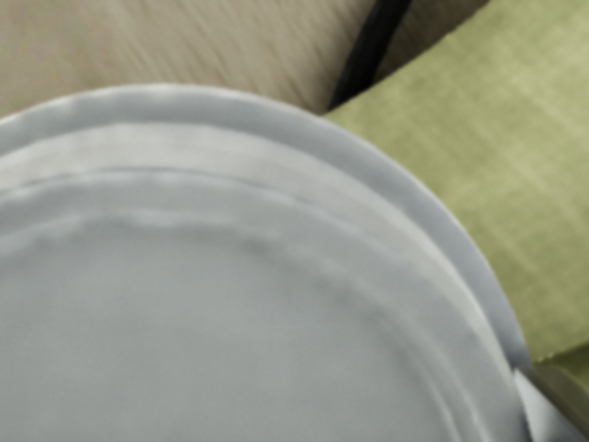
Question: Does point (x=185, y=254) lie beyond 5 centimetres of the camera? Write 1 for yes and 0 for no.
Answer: 1

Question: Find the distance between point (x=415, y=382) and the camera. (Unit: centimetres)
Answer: Somewhere near 11.5 centimetres.

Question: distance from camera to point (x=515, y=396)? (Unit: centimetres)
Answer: Close to 11.5 centimetres.

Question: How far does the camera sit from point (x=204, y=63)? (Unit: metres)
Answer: The camera is 0.218 metres from point (x=204, y=63).

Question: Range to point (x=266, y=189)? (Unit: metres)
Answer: I'd estimate 0.107 metres.

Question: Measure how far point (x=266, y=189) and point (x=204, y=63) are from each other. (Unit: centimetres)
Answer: Looks like 11.5 centimetres.

